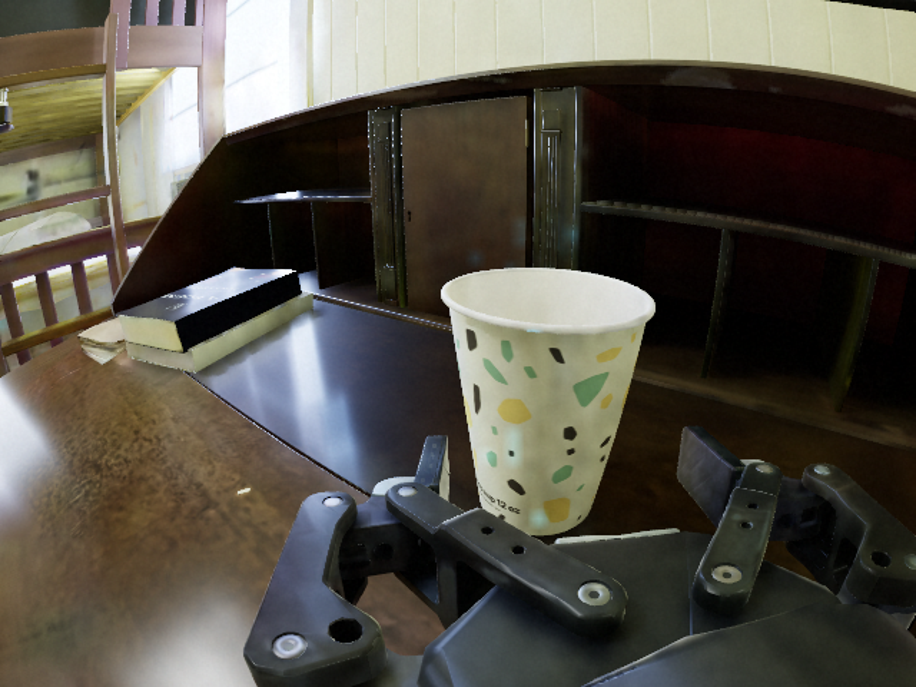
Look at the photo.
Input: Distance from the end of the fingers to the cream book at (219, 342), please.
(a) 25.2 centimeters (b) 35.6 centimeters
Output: (b)
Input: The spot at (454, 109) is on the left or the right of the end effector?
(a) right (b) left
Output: (b)
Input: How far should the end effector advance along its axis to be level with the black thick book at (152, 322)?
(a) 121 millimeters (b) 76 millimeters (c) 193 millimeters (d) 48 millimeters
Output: (c)
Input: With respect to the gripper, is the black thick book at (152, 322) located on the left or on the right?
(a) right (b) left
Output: (b)
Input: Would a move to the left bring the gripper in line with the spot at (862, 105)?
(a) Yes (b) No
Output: (b)
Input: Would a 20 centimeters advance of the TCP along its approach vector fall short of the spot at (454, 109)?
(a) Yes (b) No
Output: (a)
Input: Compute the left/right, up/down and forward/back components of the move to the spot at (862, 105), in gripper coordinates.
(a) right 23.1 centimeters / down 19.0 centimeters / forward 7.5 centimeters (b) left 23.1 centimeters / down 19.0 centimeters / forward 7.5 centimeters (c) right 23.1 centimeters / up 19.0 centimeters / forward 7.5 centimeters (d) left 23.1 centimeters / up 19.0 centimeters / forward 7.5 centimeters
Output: (c)
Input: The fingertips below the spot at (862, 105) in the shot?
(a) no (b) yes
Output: (b)
